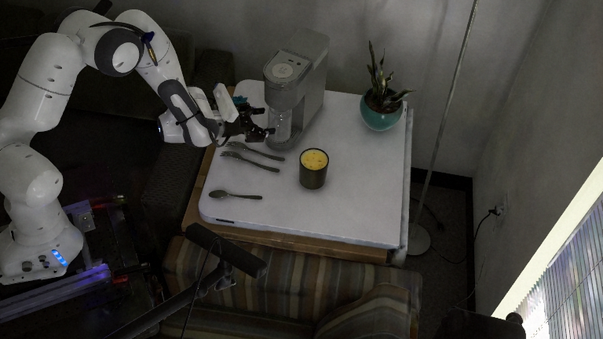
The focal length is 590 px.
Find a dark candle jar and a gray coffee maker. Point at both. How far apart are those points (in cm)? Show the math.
Dark candle jar: at (317, 167), depth ≈ 176.5 cm
Gray coffee maker: at (288, 81), depth ≈ 168.7 cm
Offset in the image plane ≈ 25.9 cm
Depth offset = 176.5 - 168.7 = 7.8 cm
Total distance = √(offset in the image plane² + depth offset²) = √(25.9² + 7.8²) = 27.0 cm
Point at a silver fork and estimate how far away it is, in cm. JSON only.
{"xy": [271, 169], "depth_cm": 186.9}
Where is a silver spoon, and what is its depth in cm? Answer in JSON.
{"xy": [221, 195], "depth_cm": 179.0}
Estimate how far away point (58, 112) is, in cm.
125.0
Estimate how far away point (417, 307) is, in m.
1.67
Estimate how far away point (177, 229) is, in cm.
195.3
